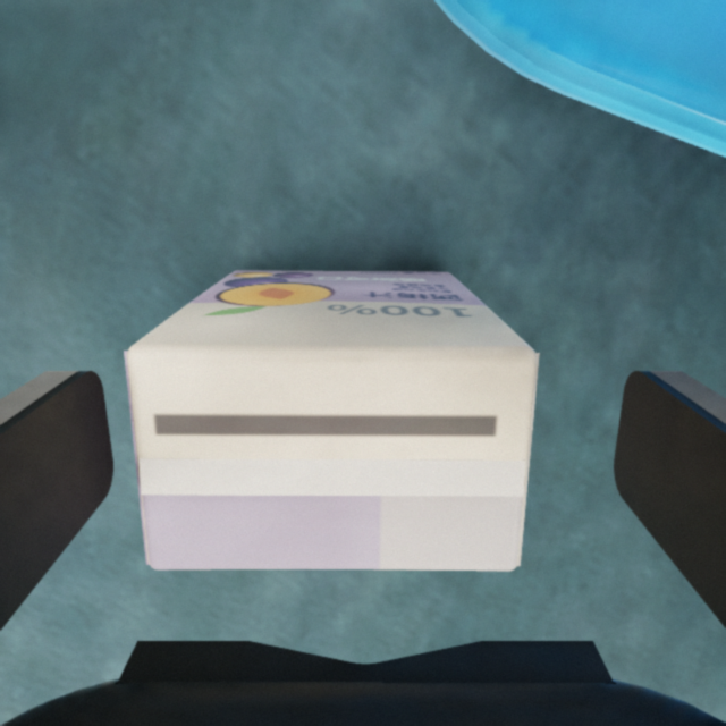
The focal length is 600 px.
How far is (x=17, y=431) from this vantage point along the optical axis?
0.07 meters

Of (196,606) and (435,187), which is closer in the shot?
(435,187)

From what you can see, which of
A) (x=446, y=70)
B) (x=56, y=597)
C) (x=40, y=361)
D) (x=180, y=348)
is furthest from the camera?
(x=56, y=597)

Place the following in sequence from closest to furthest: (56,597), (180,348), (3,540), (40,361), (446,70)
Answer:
(3,540), (180,348), (446,70), (40,361), (56,597)

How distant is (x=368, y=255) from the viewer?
6.83 inches

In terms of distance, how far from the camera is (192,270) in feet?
0.57

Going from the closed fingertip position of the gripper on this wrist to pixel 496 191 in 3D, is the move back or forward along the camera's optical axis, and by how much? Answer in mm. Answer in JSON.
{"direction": "forward", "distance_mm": 63}

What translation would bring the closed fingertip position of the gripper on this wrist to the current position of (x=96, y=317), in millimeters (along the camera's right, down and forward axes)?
(-79, -22, 72)

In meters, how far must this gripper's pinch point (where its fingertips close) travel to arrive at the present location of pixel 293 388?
0.02

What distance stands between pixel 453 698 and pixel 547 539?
18.0cm

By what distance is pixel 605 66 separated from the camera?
6.3 centimetres

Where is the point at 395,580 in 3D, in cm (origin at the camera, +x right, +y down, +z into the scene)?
(1.1, 7.4, 20.5)

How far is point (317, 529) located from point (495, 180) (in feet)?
0.37

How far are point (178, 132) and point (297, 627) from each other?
0.17 metres

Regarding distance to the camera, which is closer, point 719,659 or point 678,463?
point 678,463

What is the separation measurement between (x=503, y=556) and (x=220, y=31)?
145 millimetres

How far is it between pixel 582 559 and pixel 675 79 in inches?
6.93

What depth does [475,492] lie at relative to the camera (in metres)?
0.10

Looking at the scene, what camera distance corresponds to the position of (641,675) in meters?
0.22

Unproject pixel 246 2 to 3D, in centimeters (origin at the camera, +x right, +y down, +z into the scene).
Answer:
(-3.0, -9.3, 15.5)

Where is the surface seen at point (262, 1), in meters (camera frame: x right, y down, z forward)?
(-0.026, -0.093, 0.155)

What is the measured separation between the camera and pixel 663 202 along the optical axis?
0.560 feet

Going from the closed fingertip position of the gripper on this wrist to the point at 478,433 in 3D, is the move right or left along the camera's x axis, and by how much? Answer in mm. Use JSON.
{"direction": "right", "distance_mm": 18}

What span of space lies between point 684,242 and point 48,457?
0.17 m

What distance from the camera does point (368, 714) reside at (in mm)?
34

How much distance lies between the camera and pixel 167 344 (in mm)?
93
